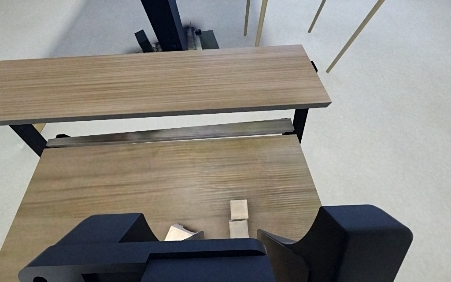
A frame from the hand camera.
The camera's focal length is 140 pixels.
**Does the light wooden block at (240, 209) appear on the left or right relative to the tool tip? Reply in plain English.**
The light wooden block at (240, 209) is positioned to the gripper's right.

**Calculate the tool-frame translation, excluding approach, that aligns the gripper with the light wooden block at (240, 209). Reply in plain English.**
The sideways and vertical offset from the gripper's axis to the light wooden block at (240, 209) is 21 mm right and 50 mm down.

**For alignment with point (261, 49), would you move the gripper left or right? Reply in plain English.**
Relative to my fingers, point (261, 49) is on my right.

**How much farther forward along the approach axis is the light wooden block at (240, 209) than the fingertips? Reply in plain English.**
Along where the gripper points, the separation between its tips and the light wooden block at (240, 209) is 87 mm.

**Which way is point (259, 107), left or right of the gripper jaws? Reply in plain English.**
Aligning the TCP with point (259, 107) requires a shift to the right.

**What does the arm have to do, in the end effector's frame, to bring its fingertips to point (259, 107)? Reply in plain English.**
Measured from the fingertips in the end effector's frame, point (259, 107) lies 52 mm right, 116 mm up and 131 mm forward.

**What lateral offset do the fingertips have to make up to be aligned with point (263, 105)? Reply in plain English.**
The side offset from the fingertips to point (263, 105) works out to 58 mm right.

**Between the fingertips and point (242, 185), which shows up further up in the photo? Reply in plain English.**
Point (242, 185) is further up in the photo.

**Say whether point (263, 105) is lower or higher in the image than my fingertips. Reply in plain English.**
Point (263, 105) is higher in the image.

